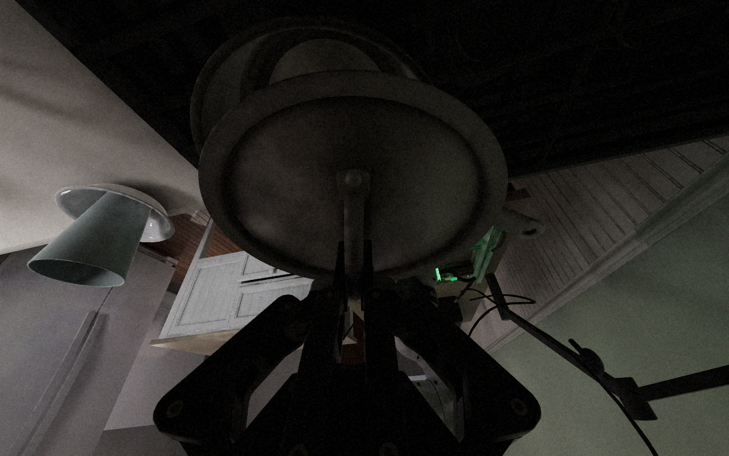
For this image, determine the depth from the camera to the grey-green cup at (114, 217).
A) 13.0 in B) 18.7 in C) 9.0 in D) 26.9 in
A
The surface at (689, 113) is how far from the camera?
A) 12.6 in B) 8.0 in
A
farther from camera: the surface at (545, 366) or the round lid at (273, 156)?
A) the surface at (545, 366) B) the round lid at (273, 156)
A
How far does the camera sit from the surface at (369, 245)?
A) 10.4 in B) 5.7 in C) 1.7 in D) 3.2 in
B
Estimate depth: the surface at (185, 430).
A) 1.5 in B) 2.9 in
B
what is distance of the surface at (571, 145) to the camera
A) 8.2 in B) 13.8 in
B
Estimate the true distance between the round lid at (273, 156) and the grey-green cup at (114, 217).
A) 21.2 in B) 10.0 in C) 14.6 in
C
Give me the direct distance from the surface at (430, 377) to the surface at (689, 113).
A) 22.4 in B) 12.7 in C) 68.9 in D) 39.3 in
A
